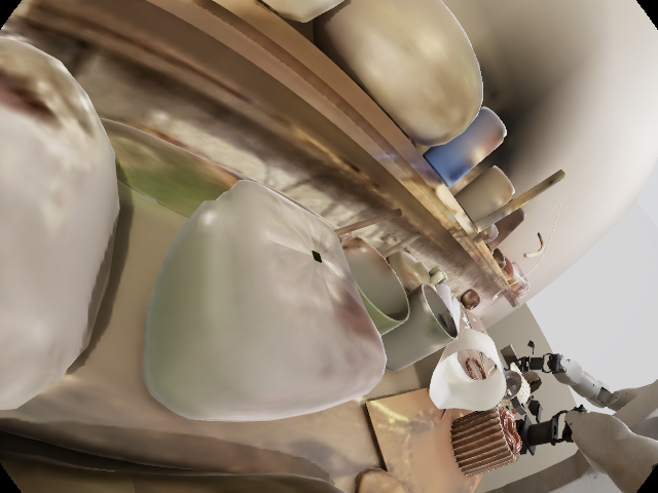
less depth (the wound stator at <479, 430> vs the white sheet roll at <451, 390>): The wound stator.
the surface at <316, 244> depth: 188 millimetres.
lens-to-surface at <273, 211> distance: 177 millimetres.
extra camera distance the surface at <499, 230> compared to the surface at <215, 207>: 436 millimetres.
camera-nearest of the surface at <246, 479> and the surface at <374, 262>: The surface at <246, 479>.
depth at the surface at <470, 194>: 456 millimetres.
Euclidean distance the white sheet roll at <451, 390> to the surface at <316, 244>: 481 millimetres.
